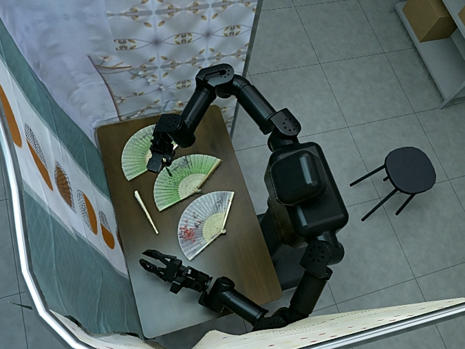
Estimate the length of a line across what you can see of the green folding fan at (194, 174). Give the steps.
Real span: about 32.0 cm
Opposite edges: (153, 190), (218, 165)
Apparent span = sqrt((218 - 153)^2 + (190 - 165)^2) = 70 px
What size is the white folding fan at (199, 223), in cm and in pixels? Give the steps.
Real span: about 30.7 cm
Opposite edges: (178, 240), (232, 198)
Apparent span = sqrt((232 - 178)^2 + (240 - 198)^2) = 68 px
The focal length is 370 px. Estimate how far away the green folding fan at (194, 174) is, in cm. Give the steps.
Distance = focal length * real span / apparent span = 370 * 32.0 / 70 = 169.1 cm
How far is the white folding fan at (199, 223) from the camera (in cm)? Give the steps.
Distance = focal length * real span / apparent span = 370 * 30.7 / 68 = 167.0 cm
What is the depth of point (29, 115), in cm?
92.0
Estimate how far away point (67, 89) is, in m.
1.495
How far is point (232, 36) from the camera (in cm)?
150.9
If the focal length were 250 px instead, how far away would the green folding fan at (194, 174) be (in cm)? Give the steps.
Distance = focal length * real span / apparent span = 250 * 32.0 / 70 = 114.3 cm
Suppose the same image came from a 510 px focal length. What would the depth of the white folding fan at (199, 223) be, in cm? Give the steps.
Distance = focal length * real span / apparent span = 510 * 30.7 / 68 = 230.2 cm
